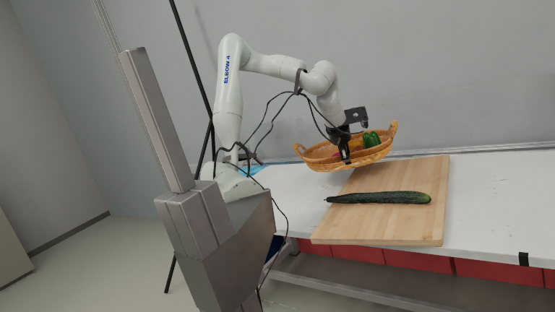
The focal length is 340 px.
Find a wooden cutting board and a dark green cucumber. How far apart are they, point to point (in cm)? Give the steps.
Wooden cutting board: pixel (370, 217), depth ≈ 100.7 cm
Dark green cucumber: pixel (373, 198), depth ≈ 106.7 cm
Offset in the image plane ≈ 5.8 cm
Depth offset = 106.7 - 100.7 = 6.0 cm
Distance = √(offset in the image plane² + depth offset²) = √(5.8² + 6.0²) = 8.3 cm
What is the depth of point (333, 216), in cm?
108.2
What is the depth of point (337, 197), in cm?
114.4
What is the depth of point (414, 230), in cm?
88.4
